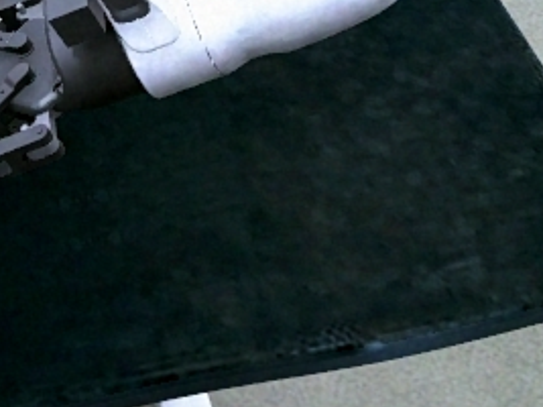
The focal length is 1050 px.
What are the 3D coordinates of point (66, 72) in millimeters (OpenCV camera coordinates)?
(-128, -82, 648)

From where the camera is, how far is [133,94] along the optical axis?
67.2 centimetres

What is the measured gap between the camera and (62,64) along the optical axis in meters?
0.65

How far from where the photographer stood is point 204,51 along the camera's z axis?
25.16 inches

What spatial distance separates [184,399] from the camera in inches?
54.93

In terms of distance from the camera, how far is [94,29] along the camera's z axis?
0.60 m

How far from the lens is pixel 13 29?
2.396 ft

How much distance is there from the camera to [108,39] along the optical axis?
0.64 meters

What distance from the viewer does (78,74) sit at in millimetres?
649

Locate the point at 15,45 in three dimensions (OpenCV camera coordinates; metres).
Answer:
(-0.168, -0.103, 0.678)

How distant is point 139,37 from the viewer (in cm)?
62.7
